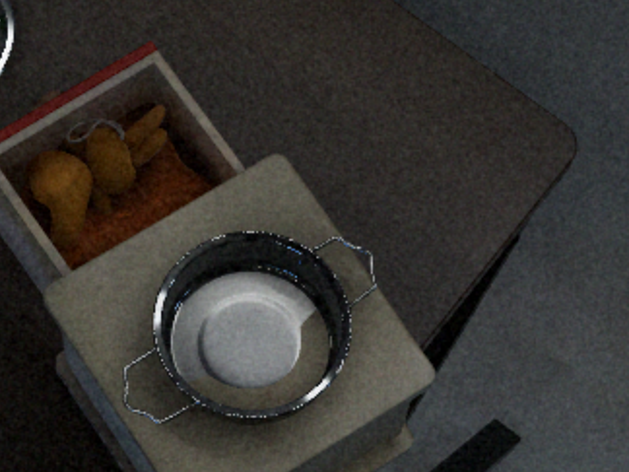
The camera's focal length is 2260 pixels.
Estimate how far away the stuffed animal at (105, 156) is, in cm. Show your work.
Actual size ~ 8.3 cm
Edge pixels: (45, 205), (164, 109)
Apparent size = sqrt((164 - 45)**2 + (205 - 109)**2) = 153 px
Depth = focal length * actual size / apparent size = 2260 * 8.3 / 153 = 122.6 cm
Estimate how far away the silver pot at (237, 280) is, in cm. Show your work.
Actual size ~ 9.8 cm
Edge pixels: (249, 231), (249, 425)
Apparent size = 425 - 231 = 194 px
Depth = focal length * actual size / apparent size = 2260 * 9.8 / 194 = 114.2 cm
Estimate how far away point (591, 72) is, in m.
2.129
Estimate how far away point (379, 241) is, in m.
1.293
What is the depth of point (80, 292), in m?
1.155
